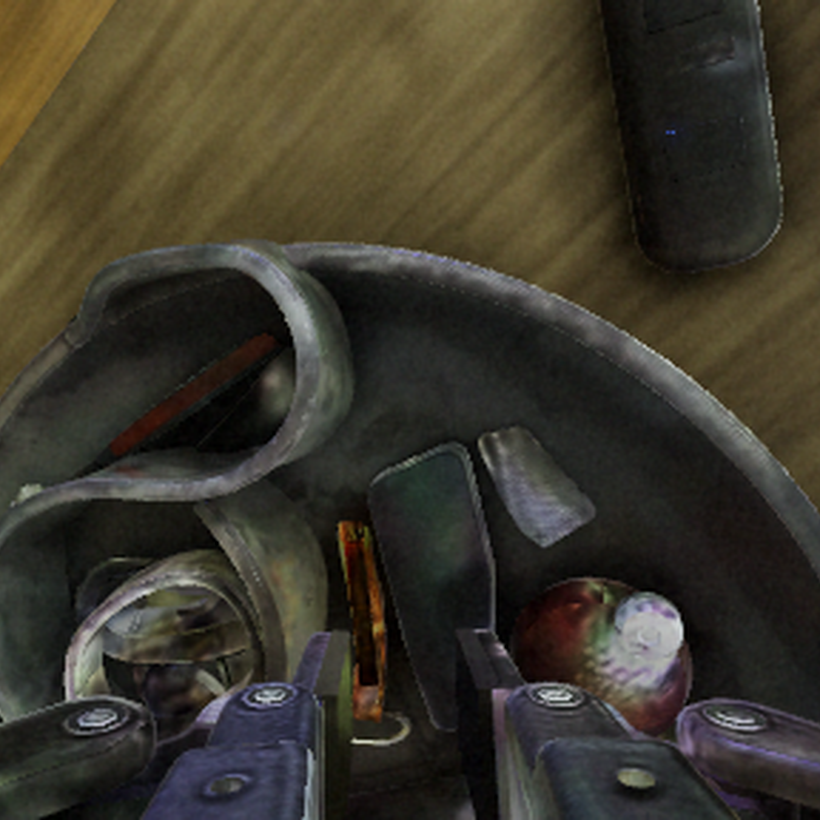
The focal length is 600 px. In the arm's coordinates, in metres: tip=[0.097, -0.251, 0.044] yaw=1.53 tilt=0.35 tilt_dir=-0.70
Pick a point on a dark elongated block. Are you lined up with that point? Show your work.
Dark elongated block: pixel (414, 536)
Going straight down, the gripper lands at: (442, 567)
Offset right in the picture ≈ -0.007 m
Offset up in the picture ≈ 0.008 m
Picture right, in the arm's axes = (cos(yaw), sin(yaw)) = (cos(1.53), sin(1.53)) = (0.041, 0.999)
Picture up, in the arm's axes = (-sin(yaw), cos(yaw)) = (-0.999, 0.041)
Move = offset right × picture right + offset up × picture up = -0.007 × (0.041, 0.999) + 0.008 × (-0.999, 0.041) = (-0.008, -0.007) m
Target = tip + move = (0.097, -0.251) + (-0.008, -0.007) = (0.089, -0.258) m
Distance to move = √((-0.008)² + (-0.007)²) = 0.011 m
Lined up (within 0.02 m)? 0.011 < 0.02, so yes
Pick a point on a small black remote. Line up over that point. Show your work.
Small black remote: pixel (673, 129)
Going straight down, the gripper lands at: (442, 567)
Offset right in the picture ≈ 0.055 m
Offset up in the picture ≈ 0.116 m
Picture right, in the arm's axes = (cos(yaw), sin(yaw)) = (cos(1.53), sin(1.53)) = (0.041, 0.999)
Picture up, in the arm's axes = (-sin(yaw), cos(yaw)) = (-0.999, 0.041)
Move = offset right × picture right + offset up × picture up = 0.055 × (0.041, 0.999) + 0.116 × (-0.999, 0.041) = (-0.114, 0.060) m
Target = tip + move = (0.097, -0.251) + (-0.114, 0.060) = (-0.017, -0.191) m
Distance to move = √((-0.114)² + 0.060²) = 0.129 m
Lined up already (within 0.02 m)? 0.129 ≥ 0.02, so no
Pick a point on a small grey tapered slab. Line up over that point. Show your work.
Small grey tapered slab: pixel (528, 479)
Going straight down, the gripper lands at: (442, 567)
Offset right in the picture ≈ 0.023 m
Offset up in the picture ≈ 0.024 m
Picture right, in the arm's axes = (cos(yaw), sin(yaw)) = (cos(1.53), sin(1.53)) = (0.041, 0.999)
Picture up, in the arm's axes = (-sin(yaw), cos(yaw)) = (-0.999, 0.041)
Move = offset right × picture right + offset up × picture up = 0.023 × (0.041, 0.999) + 0.024 × (-0.999, 0.041) = (-0.023, 0.024) m
Target = tip + move = (0.097, -0.251) + (-0.023, 0.024) = (0.074, -0.227) m
Distance to move = √((-0.023)² + 0.024²) = 0.033 m
Lined up already (within 0.02 m)? 0.033 ≥ 0.02, so no
